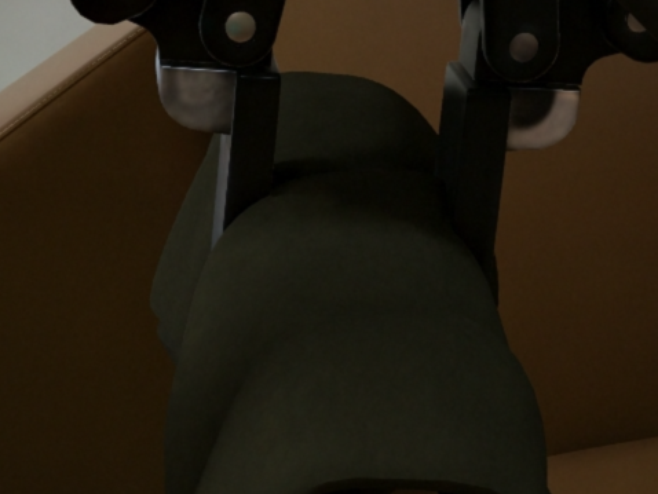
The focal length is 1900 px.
Q: So how much further back is the surface at [33, 61] than the surface at [175, 464], then in millimetres?
A: Around 1043 mm, I think.
Q: Please estimate how far the surface at [33, 61] lies from the surface at [175, 464]. Answer in millimetres.
A: About 1072 mm.
Q: What's the z-distance of the surface at [514, 286] from the camera in millimetres?
A: Somewhere near 905 mm.
Q: Estimate the distance between the camera and the surface at [420, 264]. Answer in millimetres.
A: I'd say 290 mm.
Q: Relative to the surface at [260, 281], how far back does the surface at [537, 222] sit in millimetres?
A: Around 596 mm deeper.
